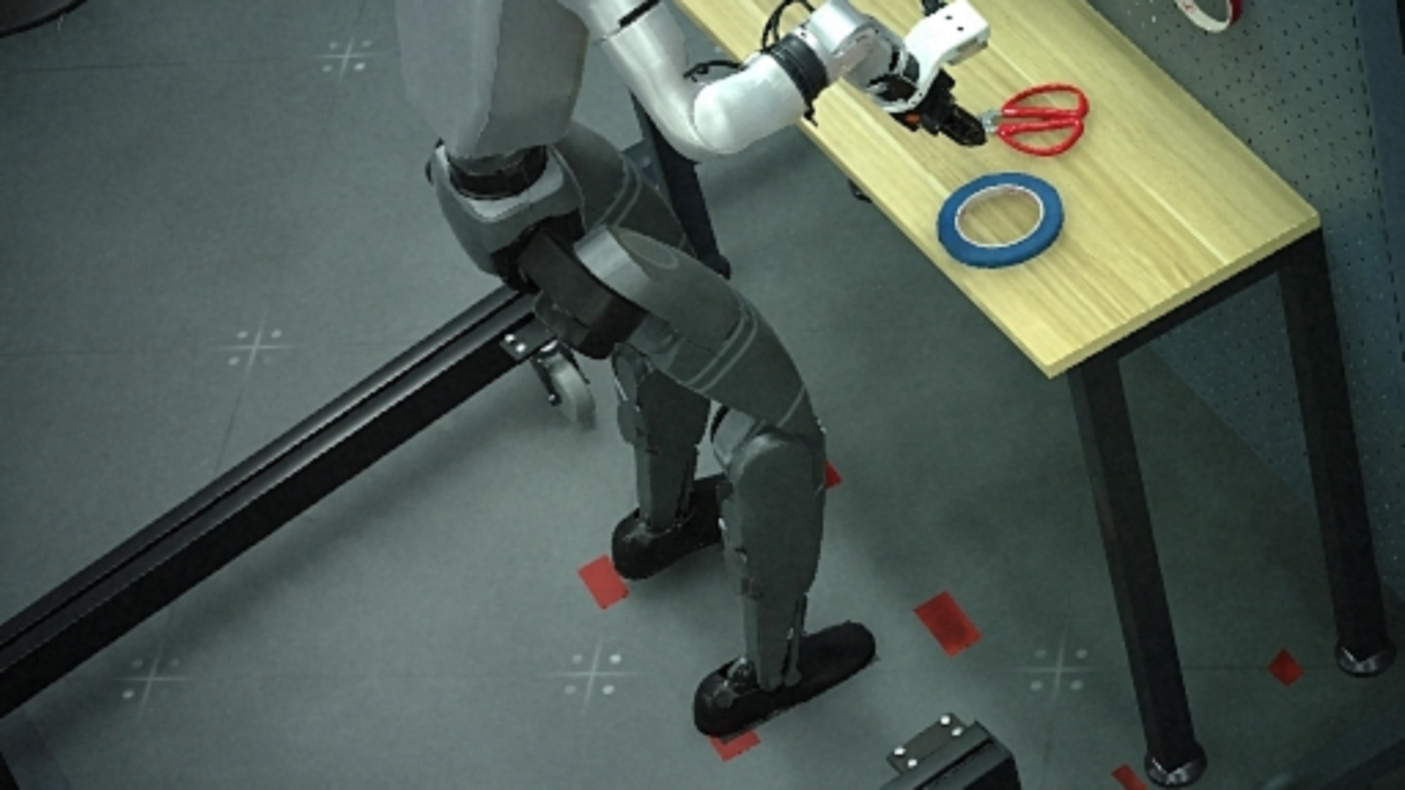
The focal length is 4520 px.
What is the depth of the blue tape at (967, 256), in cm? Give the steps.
True size ≈ 12.0 cm
Edges: (936, 220), (1064, 220)
Apparent size = 1064 - 936 = 128 px
Depth = focal length * true size / apparent size = 4520 * 12.0 / 128 = 423.8 cm
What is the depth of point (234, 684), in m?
4.83
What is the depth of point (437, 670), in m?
4.78
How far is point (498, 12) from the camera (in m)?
3.96
